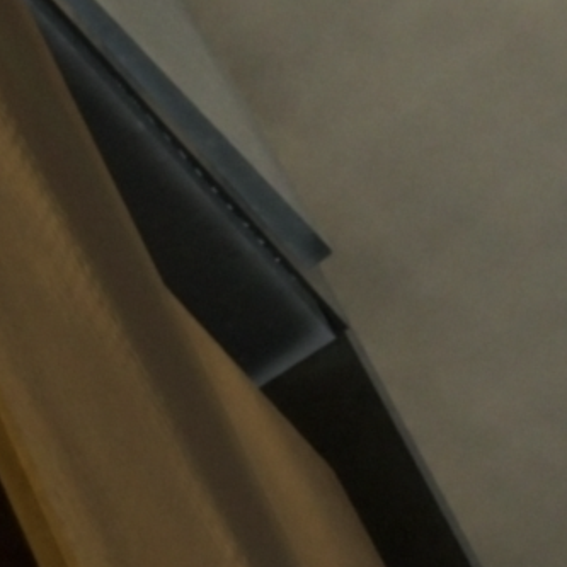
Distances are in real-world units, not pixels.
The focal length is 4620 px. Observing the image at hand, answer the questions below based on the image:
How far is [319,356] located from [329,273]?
84 millimetres

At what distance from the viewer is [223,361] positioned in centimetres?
78.7

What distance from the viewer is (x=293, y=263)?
0.835m

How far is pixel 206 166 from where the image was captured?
0.806 metres

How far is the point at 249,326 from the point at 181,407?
21.1 cm

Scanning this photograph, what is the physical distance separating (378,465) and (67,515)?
0.318 meters

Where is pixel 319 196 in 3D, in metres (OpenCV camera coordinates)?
(0.007, -0.018, 0.946)

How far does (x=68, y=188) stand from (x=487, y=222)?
286 millimetres

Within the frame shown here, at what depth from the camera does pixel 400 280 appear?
0.928m

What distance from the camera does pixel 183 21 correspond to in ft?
2.829

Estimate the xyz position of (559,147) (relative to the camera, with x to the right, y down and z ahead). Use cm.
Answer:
(5.5, -2.7, 92.7)

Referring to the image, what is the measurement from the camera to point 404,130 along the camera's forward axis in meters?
0.944

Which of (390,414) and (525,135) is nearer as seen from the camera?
(390,414)

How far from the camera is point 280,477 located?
0.766m

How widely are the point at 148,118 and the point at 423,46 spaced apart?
0.540 ft

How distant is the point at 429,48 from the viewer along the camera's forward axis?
3.120 ft

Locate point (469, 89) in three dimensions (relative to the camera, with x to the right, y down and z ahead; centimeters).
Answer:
(3.8, -3.9, 94.2)

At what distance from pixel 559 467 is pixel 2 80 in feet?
0.880

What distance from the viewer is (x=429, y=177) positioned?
93.6 centimetres
